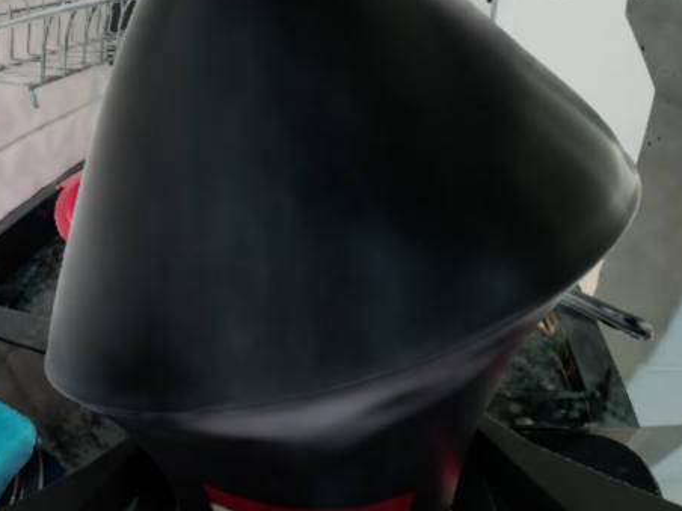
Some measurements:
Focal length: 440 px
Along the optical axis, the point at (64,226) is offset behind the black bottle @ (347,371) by 9.3 inches.
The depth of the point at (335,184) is 1.2 inches.
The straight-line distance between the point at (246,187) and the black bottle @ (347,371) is 0.6 inches.
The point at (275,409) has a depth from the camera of 1.3 inches.
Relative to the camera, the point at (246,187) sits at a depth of 1.2 inches.
